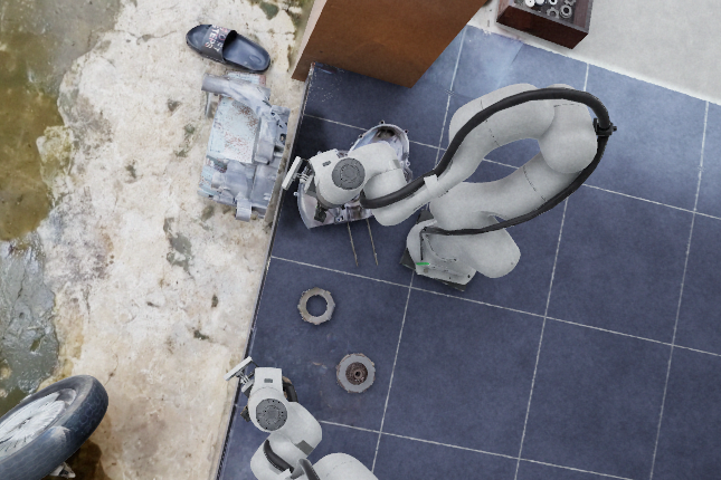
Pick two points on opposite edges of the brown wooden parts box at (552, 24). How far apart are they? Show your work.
Physical span ≈ 24.9 cm
Endpoints: (504, 24), (590, 24)
Span in pixels = 590 - 504 = 86 px
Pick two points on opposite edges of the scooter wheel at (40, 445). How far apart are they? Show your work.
Physical span ≈ 25.0 cm
Endpoints: (2, 416), (73, 471)
Span in pixels = √((73 - 2)² + (471 - 416)²) = 90 px
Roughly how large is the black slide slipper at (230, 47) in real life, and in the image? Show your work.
Physical span ≈ 26.4 cm
Endpoints: (186, 33), (270, 61)
Span in pixels = √((270 - 186)² + (61 - 33)²) = 89 px
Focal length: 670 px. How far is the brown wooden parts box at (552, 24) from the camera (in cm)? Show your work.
Distance from the camera = focal length · physical span / span in pixels = 670 · 24.9 / 86 = 194.0 cm
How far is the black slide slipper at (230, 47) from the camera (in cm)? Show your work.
Distance from the camera = focal length · physical span / span in pixels = 670 · 26.4 / 89 = 198.7 cm
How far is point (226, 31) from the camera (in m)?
2.02
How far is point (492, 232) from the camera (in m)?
1.56
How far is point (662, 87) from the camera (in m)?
2.13
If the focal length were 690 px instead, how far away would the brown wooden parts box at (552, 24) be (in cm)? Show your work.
Distance from the camera = focal length · physical span / span in pixels = 690 · 24.9 / 86 = 199.8 cm
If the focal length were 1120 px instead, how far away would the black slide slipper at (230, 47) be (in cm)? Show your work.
Distance from the camera = focal length · physical span / span in pixels = 1120 · 26.4 / 89 = 332.2 cm
